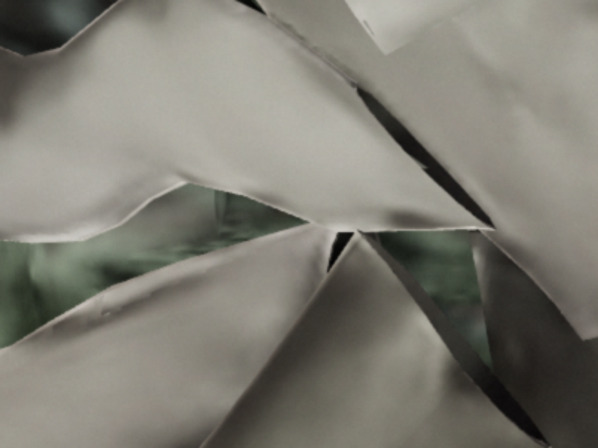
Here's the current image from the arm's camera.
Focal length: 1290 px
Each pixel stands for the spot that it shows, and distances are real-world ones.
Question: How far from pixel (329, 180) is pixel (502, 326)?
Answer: distance from pixel (502, 326) to pixel (329, 180) is roughly 4.2 cm

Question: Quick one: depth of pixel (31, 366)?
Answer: Judging by eye, pixel (31, 366) is 20.2 cm from the camera.

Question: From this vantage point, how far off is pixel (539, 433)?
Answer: Pixel (539, 433) appears at a camera distance of 19.4 cm.

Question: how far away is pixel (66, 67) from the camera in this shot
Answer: Relative to the camera, pixel (66, 67) sits at a depth of 19.9 cm.

